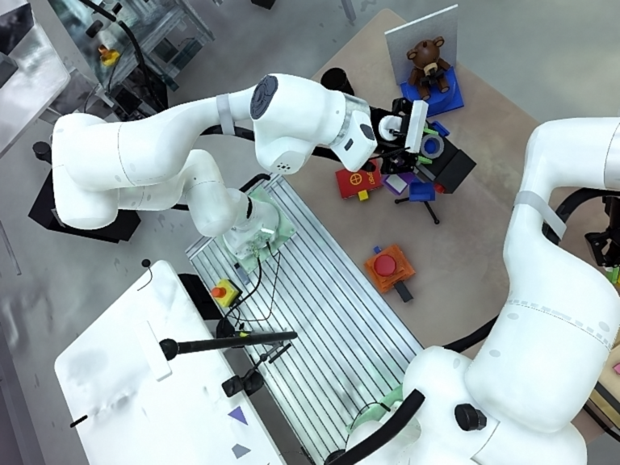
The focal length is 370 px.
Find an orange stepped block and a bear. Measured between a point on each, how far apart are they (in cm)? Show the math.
Orange stepped block: pixel (388, 269), depth: about 91.9 cm
Bear: pixel (421, 54), depth: about 89.1 cm
Difference in the image plane: about 52.9 cm
Depth difference = 91.9 - 89.1 = 2.8 cm
Distance = sqrt(difference in the image plane^2 + depth difference^2) = sqrt(52.9^2 + 2.8^2) = 53.0 cm
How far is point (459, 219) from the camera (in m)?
0.966
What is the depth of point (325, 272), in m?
1.210
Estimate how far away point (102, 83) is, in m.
1.691
